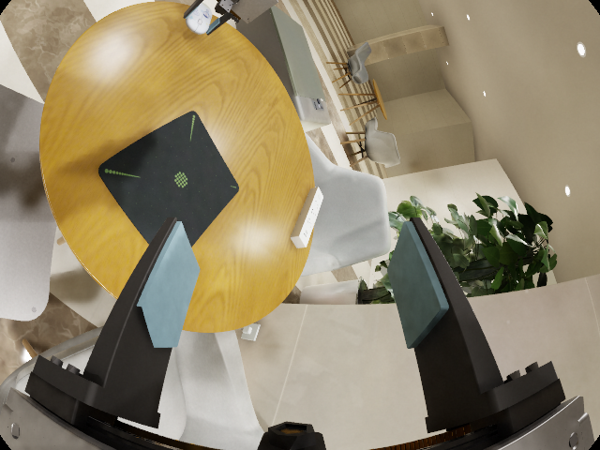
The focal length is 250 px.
Lateral offset direction of the surface at (x=229, y=289) relative to the TCP: left or right? Left.
How far forward must the end effector still travel before its fingertips draw level with the surface at (x=144, y=163) (inches)? 10.2 in.
if the hand moves 4.6 in straight ahead, does it still fall short of the surface at (x=162, y=176) Yes.
What is the projected distance from the fingertips to the surface at (x=229, y=289) along the approach direction (inches)? 8.4 in.
